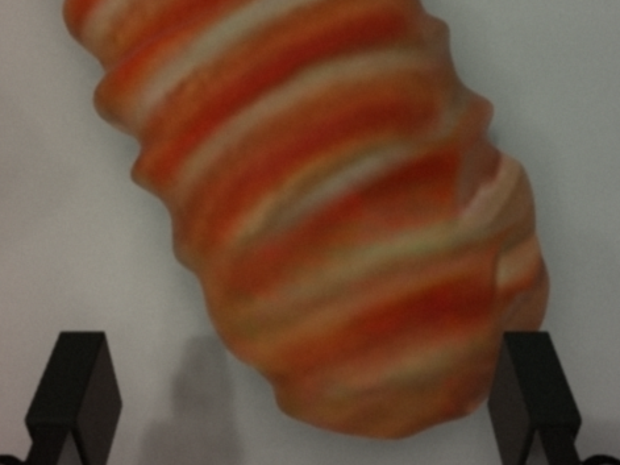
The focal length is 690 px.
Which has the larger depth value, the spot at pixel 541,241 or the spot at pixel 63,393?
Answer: the spot at pixel 541,241
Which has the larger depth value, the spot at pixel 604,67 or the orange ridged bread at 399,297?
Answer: the spot at pixel 604,67
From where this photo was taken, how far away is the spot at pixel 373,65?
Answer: about 0.117 m
